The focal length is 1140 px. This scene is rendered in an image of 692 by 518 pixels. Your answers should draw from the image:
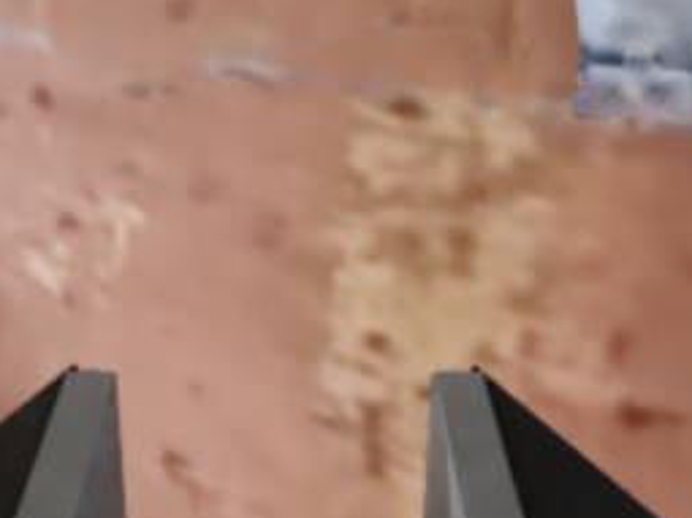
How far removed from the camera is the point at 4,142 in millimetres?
298

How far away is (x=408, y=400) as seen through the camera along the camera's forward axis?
28.4 cm

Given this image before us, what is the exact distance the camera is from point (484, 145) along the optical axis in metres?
0.254

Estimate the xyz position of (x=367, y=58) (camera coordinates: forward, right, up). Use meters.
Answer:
(0.255, 0.005, 0.045)

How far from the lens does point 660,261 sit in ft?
0.820

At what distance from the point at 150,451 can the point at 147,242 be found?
6.3cm

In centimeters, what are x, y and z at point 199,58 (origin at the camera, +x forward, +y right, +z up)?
(27.0, -3.5, 4.8)

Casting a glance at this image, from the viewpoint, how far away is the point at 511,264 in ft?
0.859

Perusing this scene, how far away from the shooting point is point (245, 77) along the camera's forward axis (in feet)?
0.877

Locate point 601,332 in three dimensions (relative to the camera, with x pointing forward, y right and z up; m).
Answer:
(0.261, 0.057, -0.016)

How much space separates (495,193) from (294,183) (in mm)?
49

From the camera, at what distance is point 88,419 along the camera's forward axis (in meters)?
0.133

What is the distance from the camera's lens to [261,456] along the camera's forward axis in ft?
1.004

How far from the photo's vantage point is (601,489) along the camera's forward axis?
0.409 ft
